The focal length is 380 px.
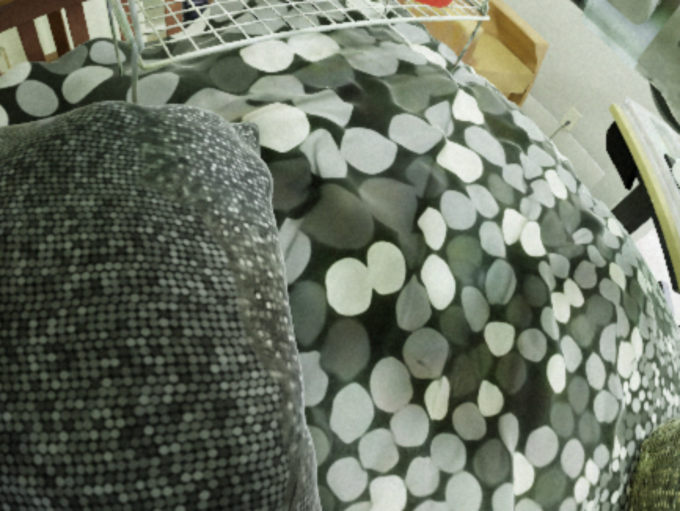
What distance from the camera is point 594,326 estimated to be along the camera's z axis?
42.5 cm

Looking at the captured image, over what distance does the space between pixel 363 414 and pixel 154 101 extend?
476 millimetres

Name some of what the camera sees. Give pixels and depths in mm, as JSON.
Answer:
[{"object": "dark pillow", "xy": [16, 329], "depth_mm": 160}, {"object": "white wire shelf rack", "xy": [137, 60], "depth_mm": 278}]

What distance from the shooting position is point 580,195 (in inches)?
22.70

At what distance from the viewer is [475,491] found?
0.305 m

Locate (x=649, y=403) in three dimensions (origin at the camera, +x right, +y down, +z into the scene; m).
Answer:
(0.454, 0.208, 0.396)

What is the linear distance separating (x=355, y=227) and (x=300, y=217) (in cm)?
5.9

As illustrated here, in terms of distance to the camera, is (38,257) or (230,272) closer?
(38,257)

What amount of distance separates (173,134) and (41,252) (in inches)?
6.26

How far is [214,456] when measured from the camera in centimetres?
18.4

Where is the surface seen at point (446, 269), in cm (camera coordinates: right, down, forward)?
(12.7, 1.7, 44.2)

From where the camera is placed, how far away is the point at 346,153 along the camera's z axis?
1.590ft

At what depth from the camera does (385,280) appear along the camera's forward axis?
1.299 feet

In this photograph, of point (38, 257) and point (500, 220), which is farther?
point (500, 220)

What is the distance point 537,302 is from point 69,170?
0.501 meters

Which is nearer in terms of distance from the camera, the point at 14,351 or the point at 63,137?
the point at 14,351

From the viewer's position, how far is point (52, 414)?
15.1 centimetres

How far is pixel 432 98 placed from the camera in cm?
58.1
